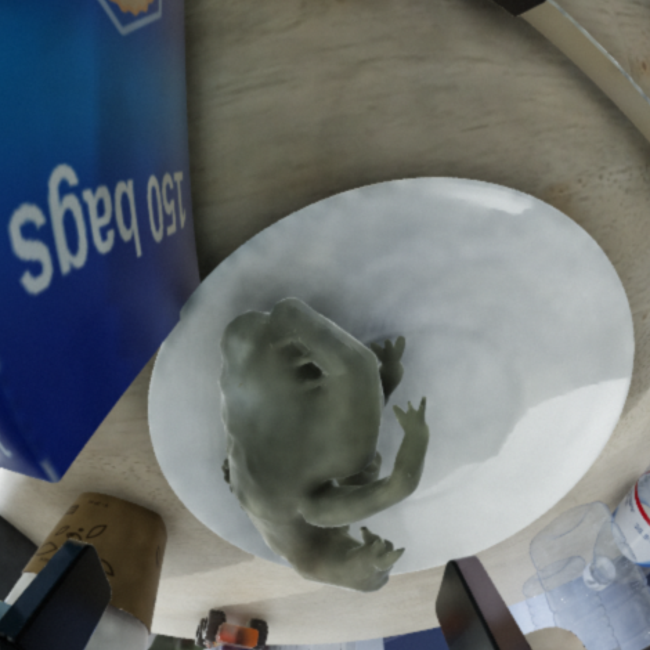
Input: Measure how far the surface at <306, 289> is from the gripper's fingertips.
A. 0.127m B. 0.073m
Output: B
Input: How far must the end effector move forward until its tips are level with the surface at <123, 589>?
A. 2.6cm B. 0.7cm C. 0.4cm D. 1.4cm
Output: A
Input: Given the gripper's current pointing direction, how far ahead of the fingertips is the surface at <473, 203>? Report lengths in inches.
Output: 0.3in
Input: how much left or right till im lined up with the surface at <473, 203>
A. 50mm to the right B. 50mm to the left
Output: A
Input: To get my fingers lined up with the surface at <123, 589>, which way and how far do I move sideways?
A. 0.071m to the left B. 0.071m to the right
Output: A
